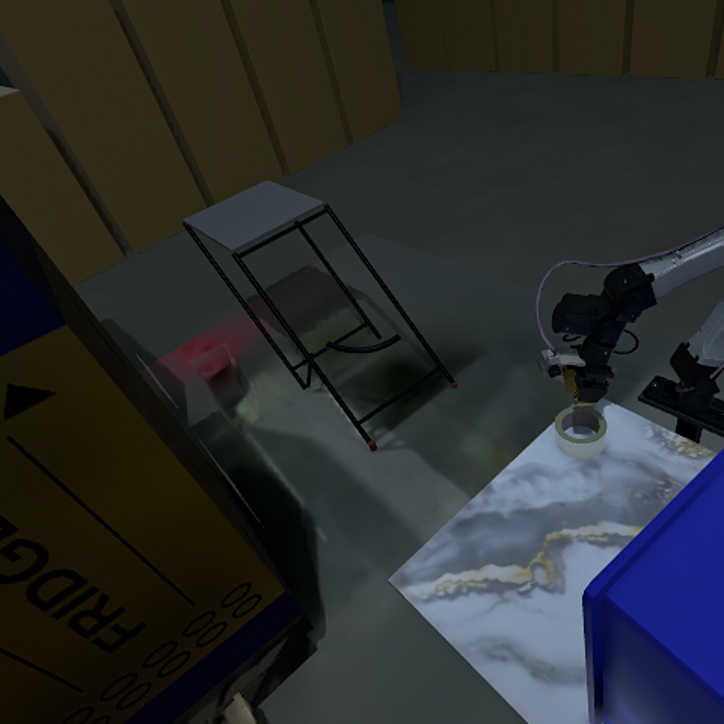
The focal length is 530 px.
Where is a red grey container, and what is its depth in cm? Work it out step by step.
Position in the image: (227, 392)
Edges: (207, 351), (253, 425)
Apparent size = √((253 - 207)² + (425 - 351)²) = 87 px
True size ≈ 39.7 cm
Distance = focal length · true size / apparent size = 530 · 39.7 / 87 = 241.9 cm
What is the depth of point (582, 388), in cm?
99.3
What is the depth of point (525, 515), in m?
1.021
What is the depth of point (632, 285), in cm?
88.3
